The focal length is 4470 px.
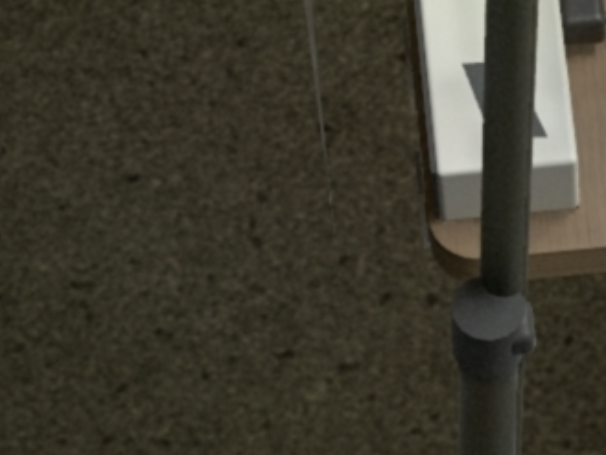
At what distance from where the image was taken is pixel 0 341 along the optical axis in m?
3.082

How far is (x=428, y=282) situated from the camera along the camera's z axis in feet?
10.110

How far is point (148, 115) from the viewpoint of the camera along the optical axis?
316.6cm

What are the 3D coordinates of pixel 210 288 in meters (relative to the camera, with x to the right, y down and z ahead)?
(-0.064, 0.042, 3.092)

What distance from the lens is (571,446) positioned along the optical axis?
3.011 m

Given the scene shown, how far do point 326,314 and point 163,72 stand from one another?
232mm

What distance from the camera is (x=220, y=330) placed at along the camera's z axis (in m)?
3.074

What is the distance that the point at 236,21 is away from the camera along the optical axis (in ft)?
10.498

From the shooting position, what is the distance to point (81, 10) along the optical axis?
3214 millimetres

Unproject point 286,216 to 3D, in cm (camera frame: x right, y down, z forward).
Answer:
(-1.2, -0.8, 311.6)

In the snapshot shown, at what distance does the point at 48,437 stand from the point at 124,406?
0.183ft

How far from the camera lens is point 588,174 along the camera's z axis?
2.123m

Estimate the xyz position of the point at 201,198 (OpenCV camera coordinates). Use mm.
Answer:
(-71, -21, 3128)

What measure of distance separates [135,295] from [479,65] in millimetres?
1018

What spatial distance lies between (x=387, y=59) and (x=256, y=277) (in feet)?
0.644

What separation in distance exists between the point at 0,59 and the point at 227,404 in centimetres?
32.9

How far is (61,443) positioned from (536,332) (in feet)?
1.091

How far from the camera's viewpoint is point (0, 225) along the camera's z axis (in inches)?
123.18
